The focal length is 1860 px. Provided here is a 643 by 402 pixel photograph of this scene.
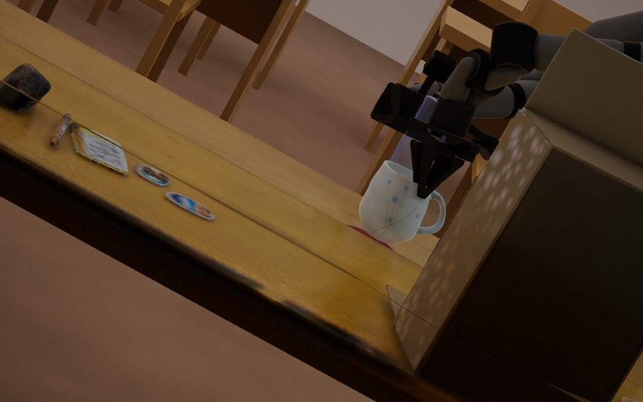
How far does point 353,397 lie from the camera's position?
4.502 metres

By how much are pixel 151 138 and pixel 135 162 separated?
0.143 meters

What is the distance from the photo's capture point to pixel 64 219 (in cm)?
254.5

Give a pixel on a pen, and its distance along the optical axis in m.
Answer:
(59, 129), 2.216 m

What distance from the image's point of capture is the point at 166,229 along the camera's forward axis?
6.924ft

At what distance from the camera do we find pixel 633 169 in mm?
2136

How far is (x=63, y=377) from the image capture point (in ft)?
12.245

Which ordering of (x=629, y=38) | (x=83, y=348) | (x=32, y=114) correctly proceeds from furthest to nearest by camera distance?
(x=83, y=348)
(x=629, y=38)
(x=32, y=114)

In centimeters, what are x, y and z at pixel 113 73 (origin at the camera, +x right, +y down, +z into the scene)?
(-32.2, -19.8, 288.2)

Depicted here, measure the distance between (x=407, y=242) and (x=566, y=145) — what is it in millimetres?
832

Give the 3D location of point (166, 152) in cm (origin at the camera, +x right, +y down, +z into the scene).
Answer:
(-20.0, -6.3, 241.0)

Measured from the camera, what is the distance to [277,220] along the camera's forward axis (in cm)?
238.4

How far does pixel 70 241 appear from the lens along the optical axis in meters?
4.490

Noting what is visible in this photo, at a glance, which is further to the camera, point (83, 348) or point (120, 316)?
point (120, 316)

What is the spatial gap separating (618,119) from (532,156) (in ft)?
0.551

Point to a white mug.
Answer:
(383,208)

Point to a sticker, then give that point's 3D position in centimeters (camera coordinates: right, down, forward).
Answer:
[154,173], at (-20.5, -3.3, 228.1)

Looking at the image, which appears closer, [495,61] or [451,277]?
[451,277]

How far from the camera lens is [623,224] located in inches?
80.66

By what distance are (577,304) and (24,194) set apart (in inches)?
33.20
